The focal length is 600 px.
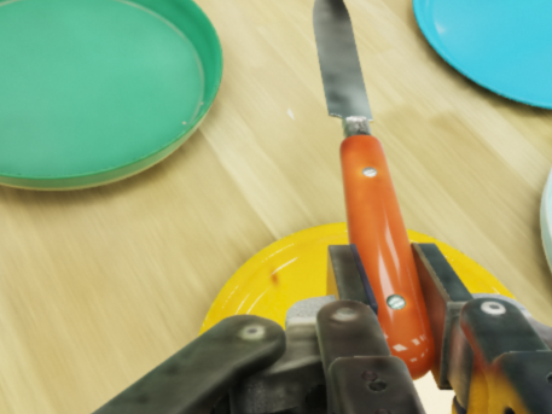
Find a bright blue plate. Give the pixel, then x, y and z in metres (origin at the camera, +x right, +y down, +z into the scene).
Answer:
(469, 21), at (0.147, -0.141, 0.452)

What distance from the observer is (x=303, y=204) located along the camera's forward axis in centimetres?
33.9

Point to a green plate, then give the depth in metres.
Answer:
(115,59), 0.382 metres

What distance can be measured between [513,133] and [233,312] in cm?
22.9

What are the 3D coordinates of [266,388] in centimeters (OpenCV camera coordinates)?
(-0.2, 3.4, 11.0)

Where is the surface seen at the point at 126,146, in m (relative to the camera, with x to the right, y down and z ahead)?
(-0.085, -0.034, 0.343)

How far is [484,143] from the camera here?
38.5 centimetres

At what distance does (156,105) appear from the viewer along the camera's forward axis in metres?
0.364

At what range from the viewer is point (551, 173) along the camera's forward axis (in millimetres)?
344

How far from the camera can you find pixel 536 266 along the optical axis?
1.096ft

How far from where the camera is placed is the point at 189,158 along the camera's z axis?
1.140 feet

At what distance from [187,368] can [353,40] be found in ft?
0.600

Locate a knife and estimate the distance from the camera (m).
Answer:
(364, 222), 0.163 m

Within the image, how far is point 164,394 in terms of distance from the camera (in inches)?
3.66

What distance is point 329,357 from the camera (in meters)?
0.102
